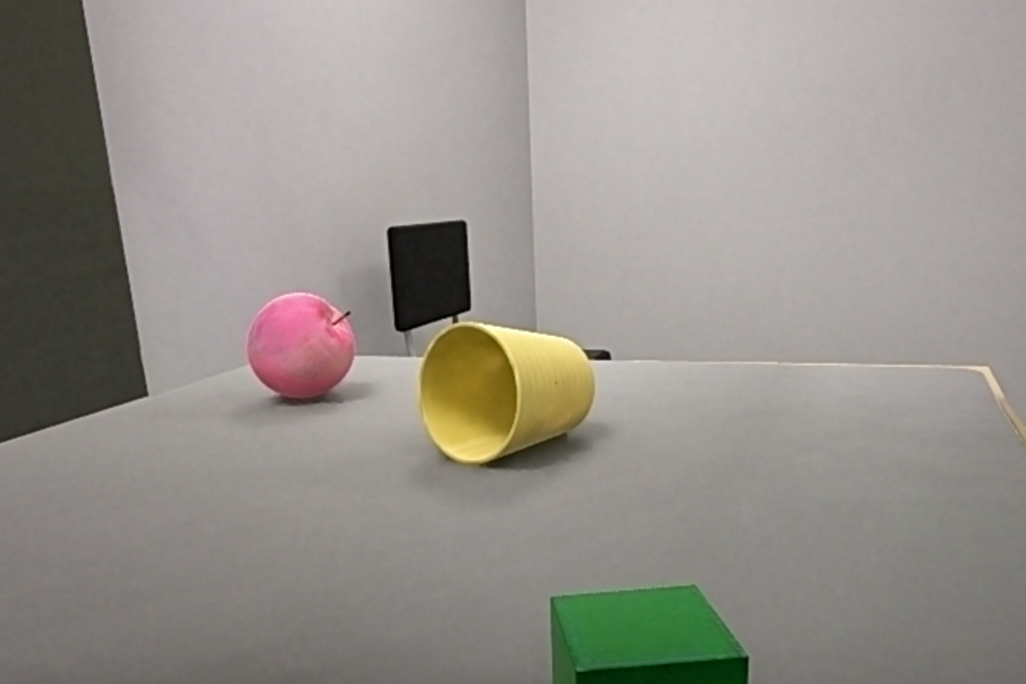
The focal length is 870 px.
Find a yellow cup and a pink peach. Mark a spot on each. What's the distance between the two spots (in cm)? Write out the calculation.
Yellow cup: at (473, 414), depth: about 51.6 cm
Pink peach: at (315, 348), depth: about 62.5 cm
Difference in the image plane: about 12.7 cm
Depth difference = 62.5 - 51.6 = 10.9 cm
Straight-line distance = sqrt(difference in the image plane^2 + depth difference^2) = sqrt(12.7^2 + 10.9^2) = 16.7 cm
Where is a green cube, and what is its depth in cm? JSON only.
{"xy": [674, 672], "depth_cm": 19.4}
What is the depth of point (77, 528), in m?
0.412
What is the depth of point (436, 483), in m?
0.449
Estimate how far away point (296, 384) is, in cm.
63.7
